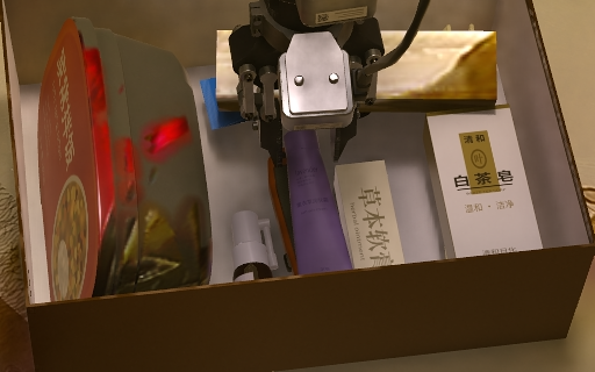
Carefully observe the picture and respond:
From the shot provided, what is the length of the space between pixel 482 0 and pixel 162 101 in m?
0.250

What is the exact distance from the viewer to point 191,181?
45.90 inches

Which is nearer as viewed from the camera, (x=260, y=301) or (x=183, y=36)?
(x=260, y=301)

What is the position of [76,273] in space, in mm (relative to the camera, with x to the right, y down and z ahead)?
(-136, 54, 1152)

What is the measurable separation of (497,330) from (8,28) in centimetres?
37.9

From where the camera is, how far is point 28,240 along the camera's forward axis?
3.967 ft

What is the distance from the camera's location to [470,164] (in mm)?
1208

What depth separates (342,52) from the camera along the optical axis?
1.082m

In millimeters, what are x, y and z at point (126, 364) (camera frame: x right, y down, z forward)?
(-105, 109, 1150)

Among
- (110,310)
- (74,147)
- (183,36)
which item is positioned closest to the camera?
(110,310)

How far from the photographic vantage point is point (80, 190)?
3.790 feet

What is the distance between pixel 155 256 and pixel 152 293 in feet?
0.165

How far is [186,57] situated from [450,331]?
28.1 centimetres

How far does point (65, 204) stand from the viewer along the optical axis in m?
1.188

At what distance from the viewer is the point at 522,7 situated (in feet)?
4.025

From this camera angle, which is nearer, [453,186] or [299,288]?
[299,288]

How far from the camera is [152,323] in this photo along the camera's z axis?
3.652 feet
